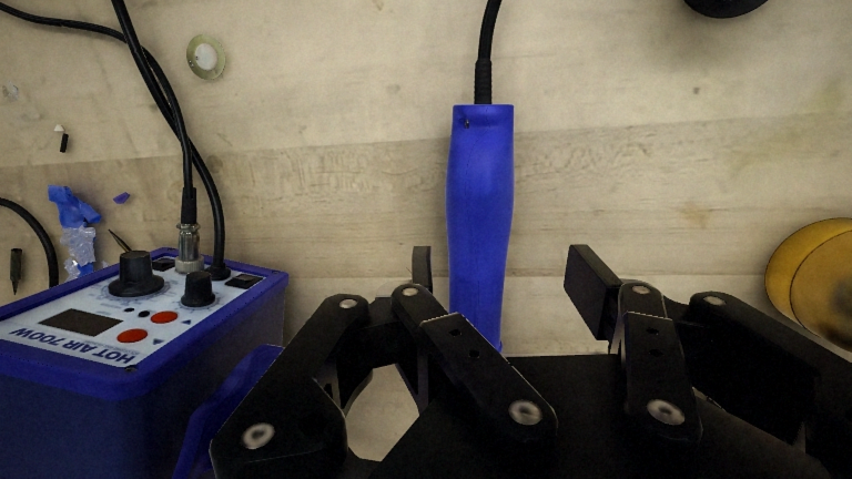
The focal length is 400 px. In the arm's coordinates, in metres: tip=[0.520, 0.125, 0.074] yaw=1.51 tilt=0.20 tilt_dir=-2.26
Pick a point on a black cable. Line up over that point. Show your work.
Black cable: at (179, 118)
Going straight down, the gripper lands at: (495, 235)
Offset right in the picture ≈ -0.199 m
Offset up in the picture ≈ 0.063 m
Picture right, in the arm's axes = (cos(yaw), sin(yaw)) = (cos(1.51), sin(1.51)) = (0.061, 0.998)
Picture up, in the arm's axes = (-sin(yaw), cos(yaw)) = (-0.998, 0.061)
Move = offset right · picture right + offset up · picture up = -0.199 · (0.061, 0.998) + 0.063 · (-0.998, 0.061) = (-0.075, -0.195) m
New position = tip + move = (0.520, 0.125) + (-0.075, -0.195) = (0.445, -0.070) m
Distance to move = √((-0.075)² + (-0.195)²) = 0.209 m
Lined up already (within 0.02 m)? 0.209 ≥ 0.02, so no
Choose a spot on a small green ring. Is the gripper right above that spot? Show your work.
Small green ring: at (209, 65)
Going straight down, the gripper lands at: (495, 235)
Offset right in the picture ≈ -0.187 m
Offset up in the picture ≈ 0.096 m
Picture right, in the arm's axes = (cos(yaw), sin(yaw)) = (cos(1.51), sin(1.51)) = (0.061, 0.998)
Picture up, in the arm's axes = (-sin(yaw), cos(yaw)) = (-0.998, 0.061)
Move = offset right · picture right + offset up · picture up = -0.187 · (0.061, 0.998) + 0.096 · (-0.998, 0.061) = (-0.107, -0.181) m
New position = tip + move = (0.520, 0.125) + (-0.107, -0.181) = (0.413, -0.056) m
Distance to move = √((-0.107)² + (-0.181)²) = 0.210 m
Lined up (within 0.02 m)? 0.210 ≥ 0.02, so no
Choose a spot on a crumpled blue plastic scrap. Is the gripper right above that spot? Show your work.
Crumpled blue plastic scrap: at (79, 236)
Going straight down, the gripper lands at: (495, 235)
Offset right in the picture ≈ -0.309 m
Offset up in the picture ≈ -0.022 m
Picture right, in the arm's axes = (cos(yaw), sin(yaw)) = (cos(1.51), sin(1.51)) = (0.061, 0.998)
Picture up, in the arm's axes = (-sin(yaw), cos(yaw)) = (-0.998, 0.061)
Move = offset right · picture right + offset up · picture up = -0.309 · (0.061, 0.998) + (-0.022) · (-0.998, 0.061) = (0.003, -0.310) m
New position = tip + move = (0.520, 0.125) + (0.003, -0.310) = (0.523, -0.185) m
Distance to move = √(0.003² + (-0.310)²) = 0.310 m
Lined up (within 0.02 m)? 0.310 ≥ 0.02, so no
